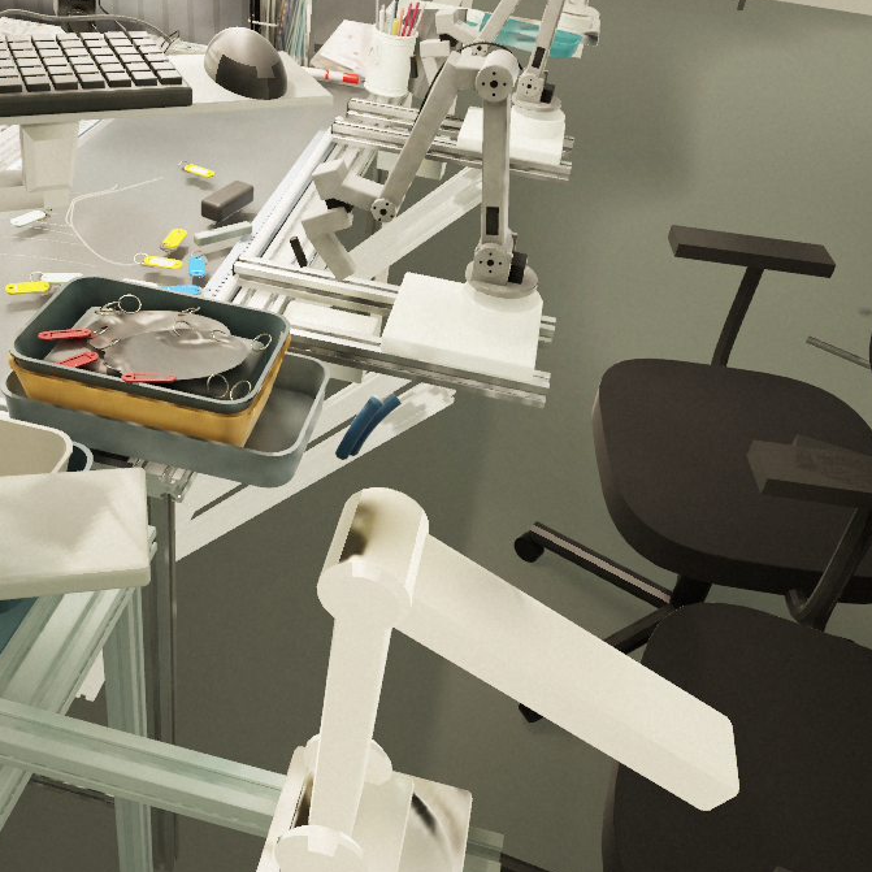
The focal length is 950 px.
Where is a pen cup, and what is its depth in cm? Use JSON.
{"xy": [385, 53], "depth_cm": 177.5}
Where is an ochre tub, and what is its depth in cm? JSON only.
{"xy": [192, 423], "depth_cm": 87.7}
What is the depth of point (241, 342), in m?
0.941
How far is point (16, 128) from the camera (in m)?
1.530
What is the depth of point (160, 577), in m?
1.000
